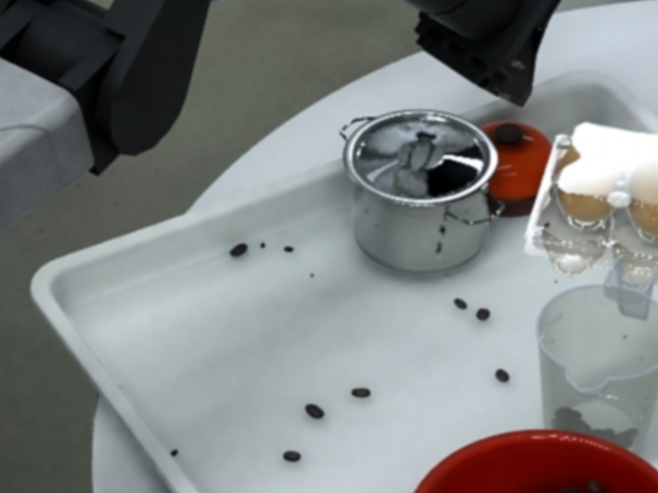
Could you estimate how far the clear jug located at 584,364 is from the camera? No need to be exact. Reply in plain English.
From the viewpoint of this photo, the clear jug located at 584,364 is 1.6 m away.
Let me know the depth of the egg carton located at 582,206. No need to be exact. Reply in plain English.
The egg carton located at 582,206 sits 1.6 m from the camera.
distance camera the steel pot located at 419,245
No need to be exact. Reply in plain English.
The steel pot located at 419,245 appears at a camera distance of 1.6 m.
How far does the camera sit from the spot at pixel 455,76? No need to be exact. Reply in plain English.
The spot at pixel 455,76 lies at roughly 1.8 m from the camera.
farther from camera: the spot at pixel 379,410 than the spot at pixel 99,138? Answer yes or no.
Yes
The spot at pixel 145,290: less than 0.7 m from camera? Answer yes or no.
No
